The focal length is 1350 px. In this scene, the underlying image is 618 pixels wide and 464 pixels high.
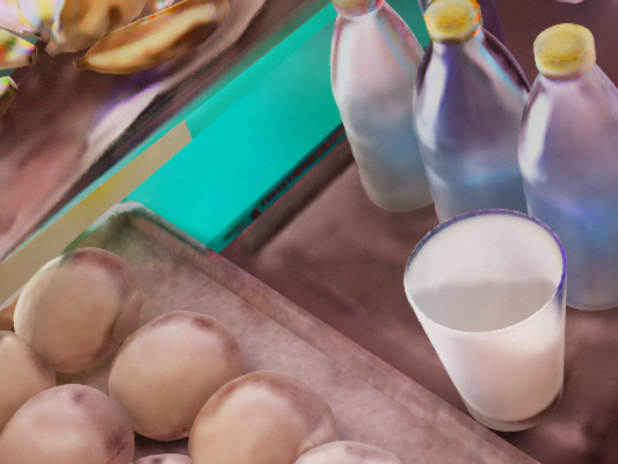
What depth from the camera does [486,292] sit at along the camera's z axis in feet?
2.377

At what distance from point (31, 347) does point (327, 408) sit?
18.9 cm

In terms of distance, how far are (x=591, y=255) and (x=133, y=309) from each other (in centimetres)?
26.3

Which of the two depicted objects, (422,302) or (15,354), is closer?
(422,302)

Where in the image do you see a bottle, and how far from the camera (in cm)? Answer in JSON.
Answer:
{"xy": [574, 190], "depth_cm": 68.3}

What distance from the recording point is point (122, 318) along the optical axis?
77.9cm

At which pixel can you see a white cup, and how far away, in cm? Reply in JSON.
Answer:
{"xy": [489, 260], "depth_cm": 71.0}

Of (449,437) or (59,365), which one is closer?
(449,437)

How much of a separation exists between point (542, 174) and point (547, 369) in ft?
0.324

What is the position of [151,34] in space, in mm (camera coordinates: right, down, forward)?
(-93, -116, 796)

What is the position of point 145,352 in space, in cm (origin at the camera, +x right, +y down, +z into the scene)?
(-8.9, 6.6, 74.1)

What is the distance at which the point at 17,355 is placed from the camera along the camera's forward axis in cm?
77.6

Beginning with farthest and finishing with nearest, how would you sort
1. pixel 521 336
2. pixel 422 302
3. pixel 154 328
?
pixel 154 328
pixel 422 302
pixel 521 336

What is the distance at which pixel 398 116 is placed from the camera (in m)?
0.781

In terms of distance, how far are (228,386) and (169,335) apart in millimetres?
53

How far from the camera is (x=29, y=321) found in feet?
2.572

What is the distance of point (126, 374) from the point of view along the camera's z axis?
740 millimetres

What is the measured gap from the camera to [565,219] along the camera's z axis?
0.702 metres

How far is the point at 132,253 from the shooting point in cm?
85.5
